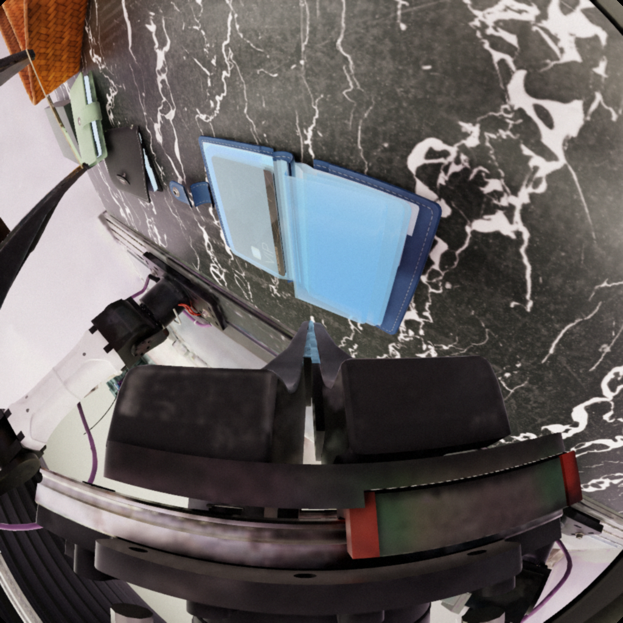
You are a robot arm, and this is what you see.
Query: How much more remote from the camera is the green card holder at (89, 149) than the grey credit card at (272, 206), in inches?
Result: around 2.3 in
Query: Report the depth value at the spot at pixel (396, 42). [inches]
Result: around 2.9 in
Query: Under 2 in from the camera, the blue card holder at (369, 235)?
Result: no
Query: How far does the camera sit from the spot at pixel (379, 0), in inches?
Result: around 2.5 in
